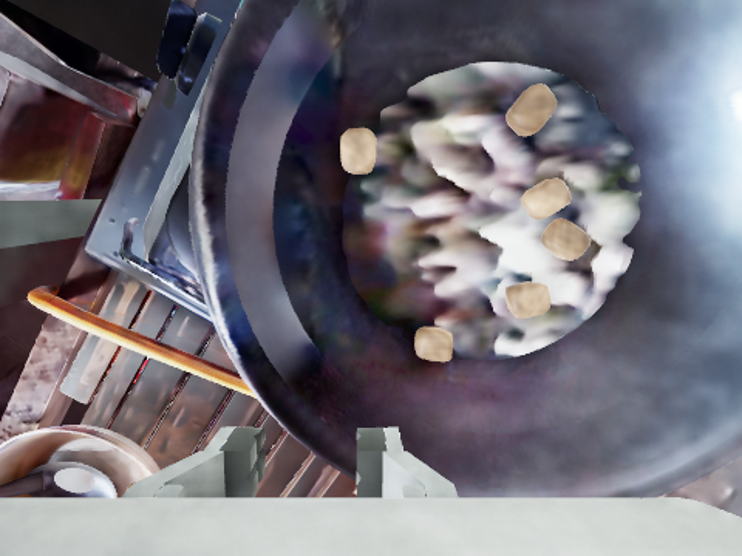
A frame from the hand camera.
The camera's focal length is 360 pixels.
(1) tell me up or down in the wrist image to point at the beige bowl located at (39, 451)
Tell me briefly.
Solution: In the picture, down.
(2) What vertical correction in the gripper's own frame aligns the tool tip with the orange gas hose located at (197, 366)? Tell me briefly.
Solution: It's 4.4 centimeters down in the gripper's frame.
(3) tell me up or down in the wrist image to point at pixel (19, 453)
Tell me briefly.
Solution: In the picture, down.
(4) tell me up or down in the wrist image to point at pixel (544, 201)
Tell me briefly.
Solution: In the picture, up.
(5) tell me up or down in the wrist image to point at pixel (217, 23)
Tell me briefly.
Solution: In the picture, up.
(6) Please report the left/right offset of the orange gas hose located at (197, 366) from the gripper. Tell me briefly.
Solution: Looks like 13.3 centimeters to the left.
